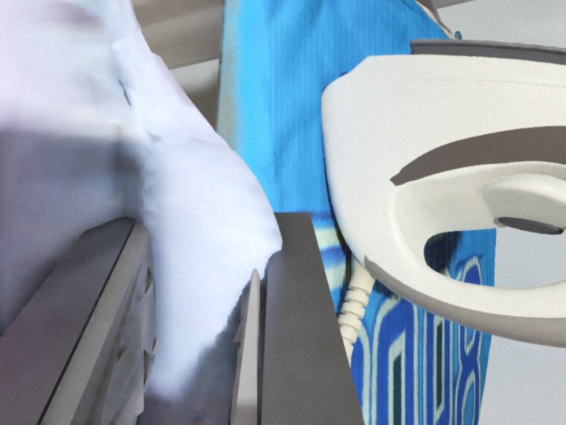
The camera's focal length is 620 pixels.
For this image, determine the depth of the white steam iron at (473, 137).

30.1 centimeters

The white steam iron at (473, 137) sideways from the fingers: how far?

10.1 centimeters right

